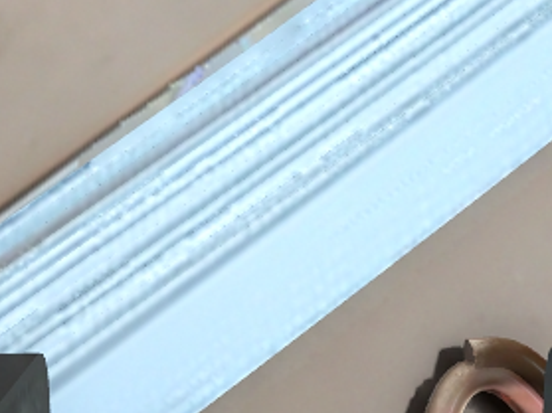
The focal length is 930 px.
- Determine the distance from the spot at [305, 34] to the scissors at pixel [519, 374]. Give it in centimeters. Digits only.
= 8.6
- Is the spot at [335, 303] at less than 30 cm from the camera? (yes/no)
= yes
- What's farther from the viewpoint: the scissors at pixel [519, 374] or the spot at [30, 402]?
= scissors at pixel [519, 374]
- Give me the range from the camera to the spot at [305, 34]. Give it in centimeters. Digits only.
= 20.6
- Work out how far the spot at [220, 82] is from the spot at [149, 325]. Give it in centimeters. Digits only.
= 5.6
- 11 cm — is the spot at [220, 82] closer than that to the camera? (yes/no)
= no
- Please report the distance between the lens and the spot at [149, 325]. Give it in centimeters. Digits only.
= 18.2
